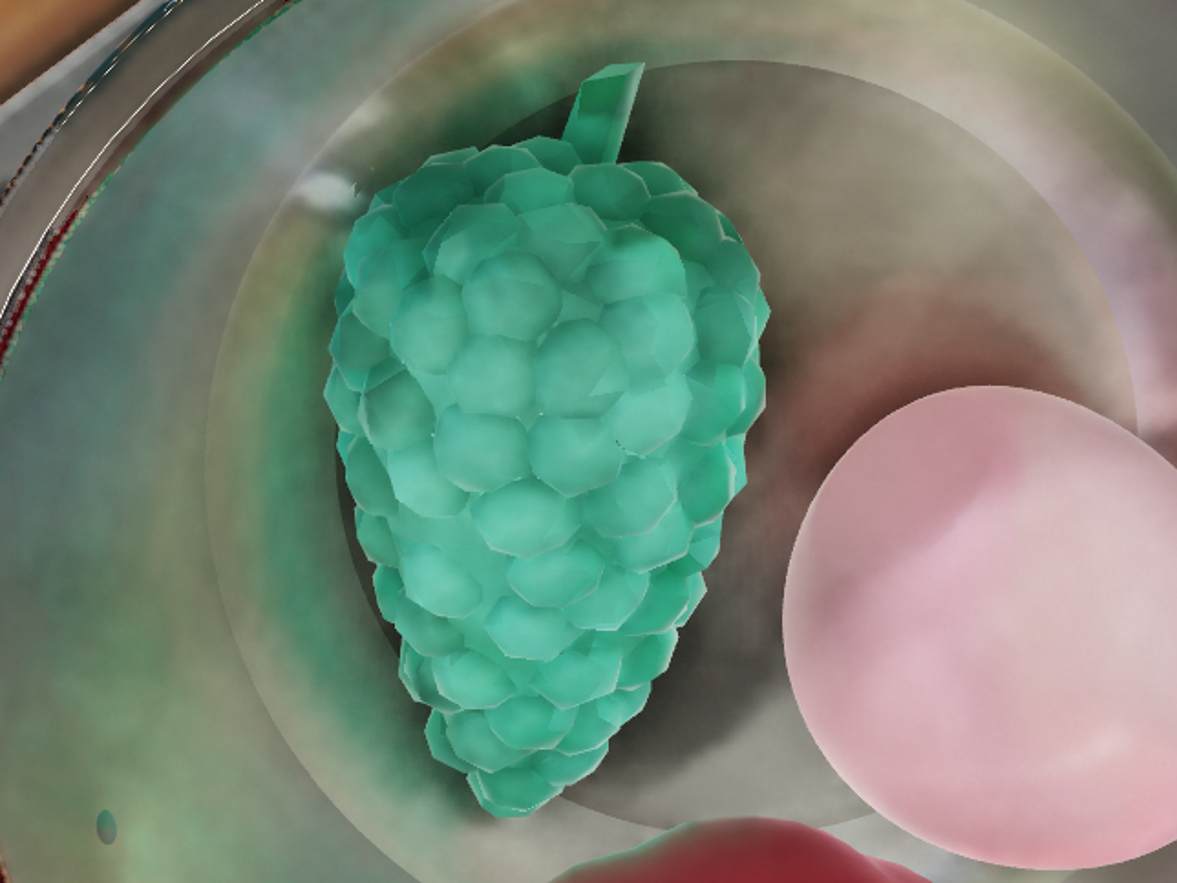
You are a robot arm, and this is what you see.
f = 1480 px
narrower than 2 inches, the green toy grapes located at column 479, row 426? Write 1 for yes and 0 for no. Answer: 1
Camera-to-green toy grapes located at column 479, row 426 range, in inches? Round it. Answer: About 5 inches.
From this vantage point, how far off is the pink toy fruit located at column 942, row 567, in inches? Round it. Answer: About 5 inches.
